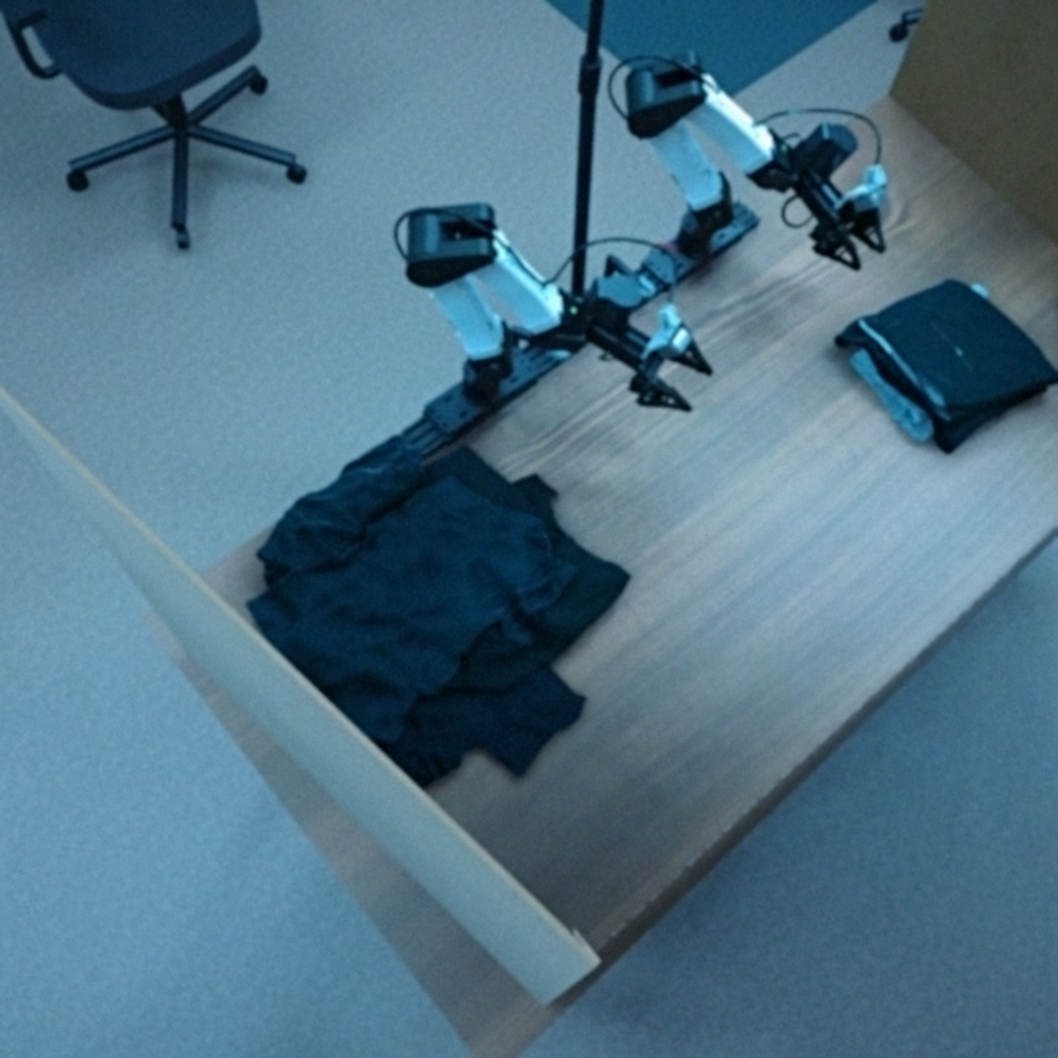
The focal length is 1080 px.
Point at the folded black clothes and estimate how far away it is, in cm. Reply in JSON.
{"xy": [922, 335], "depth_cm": 185.5}
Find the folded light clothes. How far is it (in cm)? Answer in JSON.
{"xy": [920, 427], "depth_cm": 183.3}
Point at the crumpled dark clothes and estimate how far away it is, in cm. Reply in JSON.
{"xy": [513, 723], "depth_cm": 158.5}
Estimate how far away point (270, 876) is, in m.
2.202
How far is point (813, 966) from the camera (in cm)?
216.5
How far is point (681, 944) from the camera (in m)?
2.174
